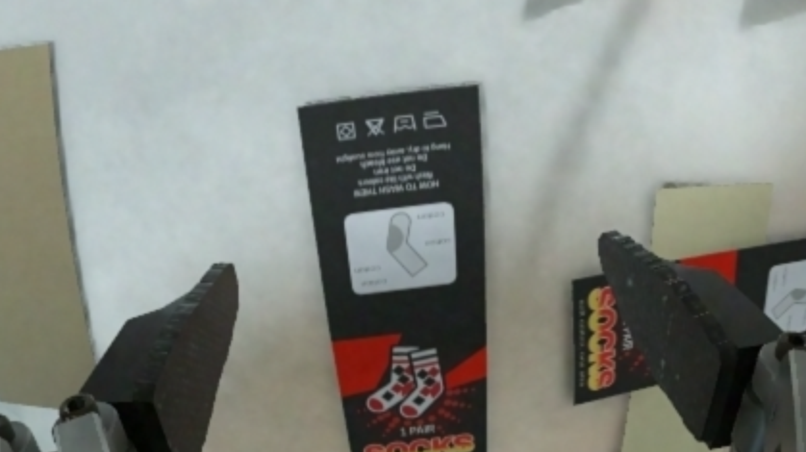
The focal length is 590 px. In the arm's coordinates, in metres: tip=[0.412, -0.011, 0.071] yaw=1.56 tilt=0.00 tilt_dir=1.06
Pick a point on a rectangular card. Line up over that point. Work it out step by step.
Rectangular card: at (691, 214)
Where the gripper would land: (397, 168)
Error right in the picture: about 0.123 m
Error up in the picture: about -0.027 m
Picture right, in the arm's axes = (cos(yaw), sin(yaw)) = (cos(1.56), sin(1.56)) = (0.011, 1.000)
Picture up, in the arm's axes = (-sin(yaw), cos(yaw)) = (-1.000, 0.011)
Move = error right * picture right + error up * picture up = 0.123 * (0.011, 1.000) + (-0.027) * (-1.000, 0.011) = (0.028, 0.123) m
New position = tip + move = (0.412, -0.011) + (0.028, 0.123) = (0.440, 0.112) m
Length of the move = sqrt(0.028^2 + 0.123^2) = 0.126 m
Already lined up (within 0.02 m)? 0.126 >= 0.02, so no
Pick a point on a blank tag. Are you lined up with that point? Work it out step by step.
Blank tag: at (12, 174)
Where the gripper would land: (397, 168)
Error right in the picture: about -0.157 m
Error up in the picture: about 0.020 m
Picture right, in the arm's axes = (cos(yaw), sin(yaw)) = (cos(1.56), sin(1.56)) = (0.011, 1.000)
Picture up, in the arm's axes = (-sin(yaw), cos(yaw)) = (-1.000, 0.011)
Move = error right * picture right + error up * picture up = -0.157 * (0.011, 1.000) + 0.020 * (-1.000, 0.011) = (-0.022, -0.157) m
New position = tip + move = (0.412, -0.011) + (-0.022, -0.157) = (0.390, -0.168) m
Length of the move = sqrt((-0.022)^2 + (-0.157)^2) = 0.159 m
Lined up (within 0.02 m)? 0.159 >= 0.02, so no
